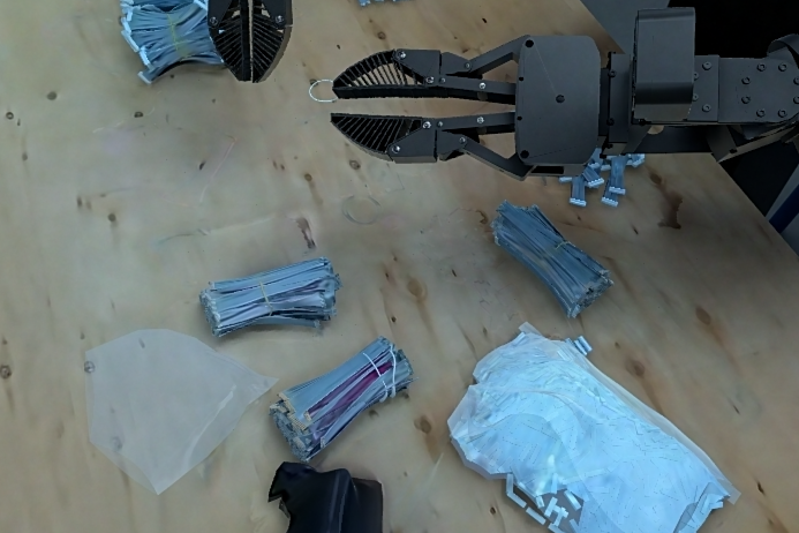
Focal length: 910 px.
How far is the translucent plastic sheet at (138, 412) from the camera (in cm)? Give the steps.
Actual size ≈ 10.9 cm
Endpoints: (102, 453), (203, 342)
Size in pixels = √((203 - 102)² + (453 - 342)²) = 150 px
Depth = focal length · actual size / size in pixels = 910 · 10.9 / 150 = 66.1 cm
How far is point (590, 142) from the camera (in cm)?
54.1
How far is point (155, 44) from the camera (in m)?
0.87
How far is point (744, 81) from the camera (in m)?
0.50
